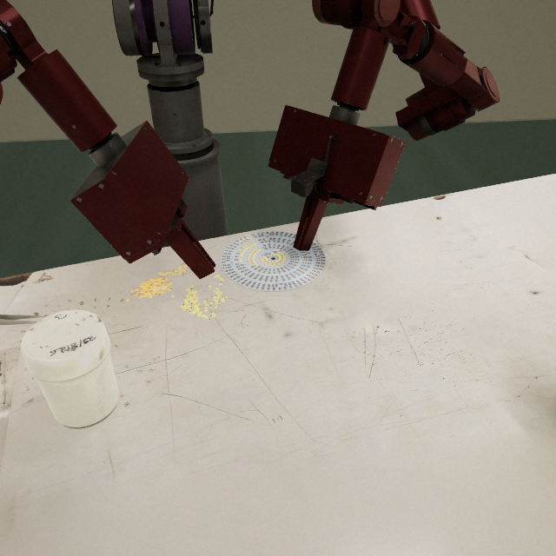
Input: i need the depth for the metal tweezers at 8,319
Use metres. No need to be exact.
Output: 0.55 metres
Input: Pixel 122,152 is how far from the camera? Use metres. No need to be exact.
Output: 0.49 metres
Input: Depth reading at the pale blue round disc at 283,270? Use metres. No need to be exact.
Output: 0.63 metres
